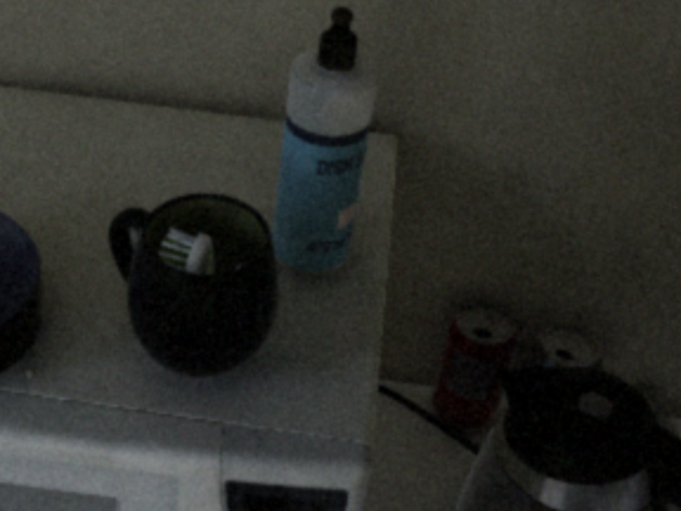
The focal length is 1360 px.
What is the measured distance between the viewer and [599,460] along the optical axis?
1.07 metres

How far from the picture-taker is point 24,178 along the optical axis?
1101 millimetres

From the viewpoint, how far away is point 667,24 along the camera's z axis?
1140mm

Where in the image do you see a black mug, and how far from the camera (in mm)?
(185, 325), 892 mm

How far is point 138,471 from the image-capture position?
916mm

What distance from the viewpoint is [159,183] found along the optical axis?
3.659 feet

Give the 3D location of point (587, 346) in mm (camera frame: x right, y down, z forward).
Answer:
(227, 85, 1310)

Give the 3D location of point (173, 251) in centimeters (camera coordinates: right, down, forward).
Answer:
(-11.1, -0.2, 90.1)

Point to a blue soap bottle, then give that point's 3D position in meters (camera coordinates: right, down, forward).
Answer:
(313, 223), at (-0.021, -0.024, 1.013)

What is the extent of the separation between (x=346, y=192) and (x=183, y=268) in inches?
6.43

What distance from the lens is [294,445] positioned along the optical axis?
36.26 inches

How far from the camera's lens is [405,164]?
4.081 ft

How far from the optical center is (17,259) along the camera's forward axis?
95.9cm
